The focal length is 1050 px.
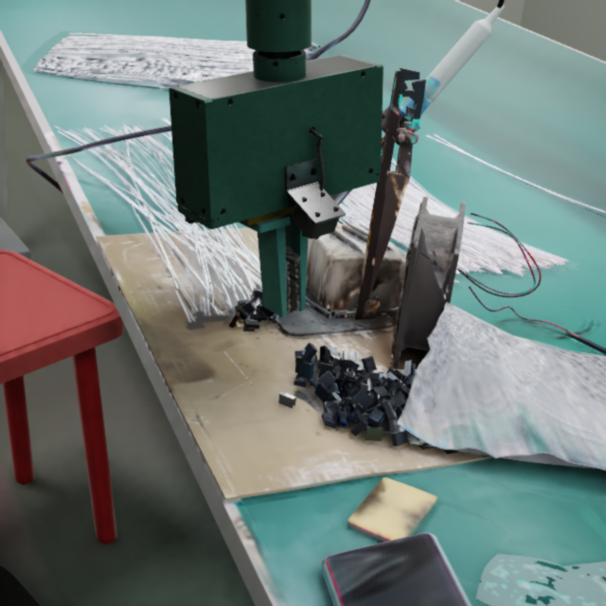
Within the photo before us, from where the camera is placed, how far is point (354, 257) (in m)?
0.973

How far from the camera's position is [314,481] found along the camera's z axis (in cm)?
74.6

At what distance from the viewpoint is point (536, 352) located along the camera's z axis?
82.1cm

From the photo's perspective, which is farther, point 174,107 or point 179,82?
point 179,82

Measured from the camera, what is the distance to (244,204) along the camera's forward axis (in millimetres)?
708

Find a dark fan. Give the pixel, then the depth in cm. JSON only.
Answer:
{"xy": [430, 255], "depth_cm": 87.8}

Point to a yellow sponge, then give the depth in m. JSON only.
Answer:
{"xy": [396, 518], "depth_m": 0.715}

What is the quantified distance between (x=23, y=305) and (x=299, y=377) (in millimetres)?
891

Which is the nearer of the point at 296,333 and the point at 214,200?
the point at 214,200

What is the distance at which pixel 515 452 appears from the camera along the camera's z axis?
2.550 feet

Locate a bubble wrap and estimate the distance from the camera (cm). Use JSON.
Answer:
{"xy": [563, 390], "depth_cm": 79.6}

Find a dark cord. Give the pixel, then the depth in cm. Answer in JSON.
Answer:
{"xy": [152, 131], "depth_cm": 127.8}

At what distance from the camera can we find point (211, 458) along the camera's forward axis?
760 millimetres

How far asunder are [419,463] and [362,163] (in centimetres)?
22.5

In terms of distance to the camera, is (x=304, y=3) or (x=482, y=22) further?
(x=482, y=22)

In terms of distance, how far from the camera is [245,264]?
1.058 metres

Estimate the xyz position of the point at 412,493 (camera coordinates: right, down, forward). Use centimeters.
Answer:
(7.7, 13.5, 74.3)

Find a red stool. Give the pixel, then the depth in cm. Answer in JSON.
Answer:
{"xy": [53, 311], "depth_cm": 163.2}

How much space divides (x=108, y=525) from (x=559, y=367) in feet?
3.983

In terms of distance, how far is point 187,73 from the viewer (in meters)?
1.697

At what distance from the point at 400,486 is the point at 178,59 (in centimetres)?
116.6

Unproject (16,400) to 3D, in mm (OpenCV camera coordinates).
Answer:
(-516, 175, 1897)
